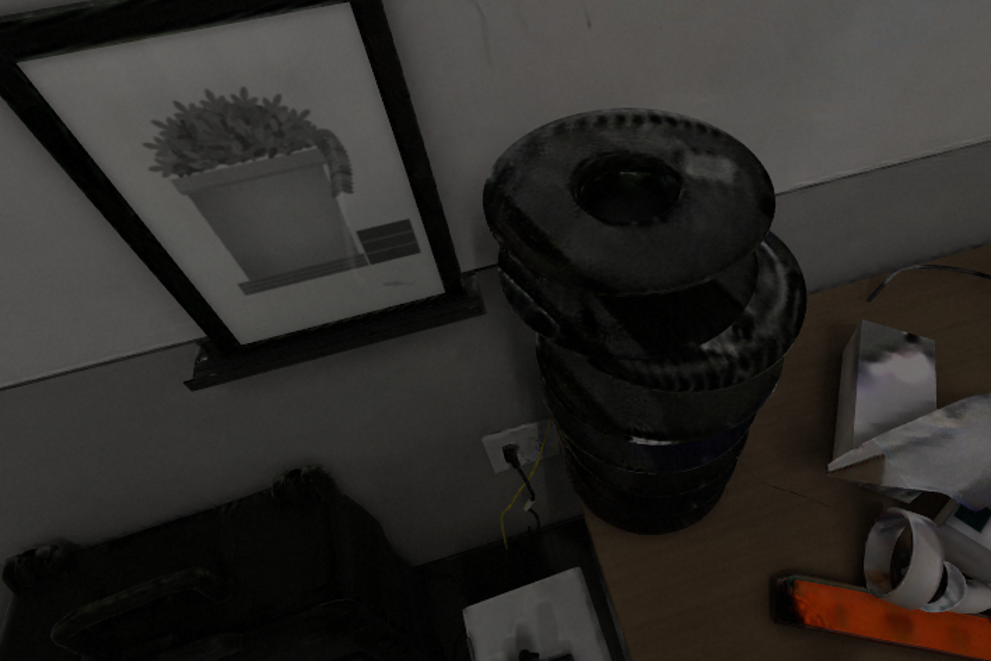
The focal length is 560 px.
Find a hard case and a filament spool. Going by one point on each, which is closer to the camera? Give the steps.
Hard case: at (318, 651), depth: about 77.8 cm
Filament spool: at (609, 245), depth: about 35.2 cm
Comparison: 35.2 < 77.8
Answer: filament spool
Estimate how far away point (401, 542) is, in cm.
119.1
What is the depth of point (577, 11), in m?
0.462
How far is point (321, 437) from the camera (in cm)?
81.9
